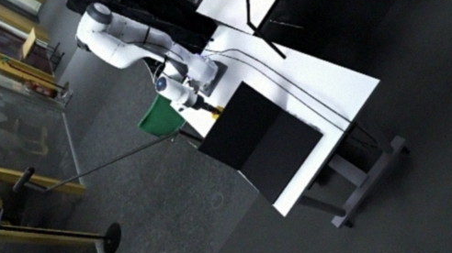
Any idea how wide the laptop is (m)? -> approx. 0.38 meters
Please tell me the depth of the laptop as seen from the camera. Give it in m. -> approx. 1.30 meters
